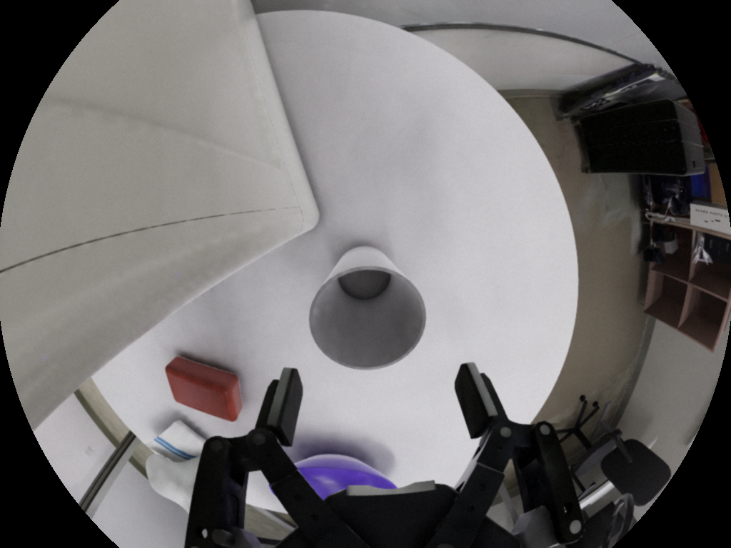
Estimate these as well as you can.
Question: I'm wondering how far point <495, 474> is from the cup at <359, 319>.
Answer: 0.155 meters

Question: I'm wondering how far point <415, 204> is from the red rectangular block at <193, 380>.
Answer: 0.309 meters

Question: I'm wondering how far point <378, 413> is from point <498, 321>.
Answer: 0.185 meters

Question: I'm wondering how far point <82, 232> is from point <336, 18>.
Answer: 0.287 meters

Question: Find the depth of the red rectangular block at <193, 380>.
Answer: 0.232 meters

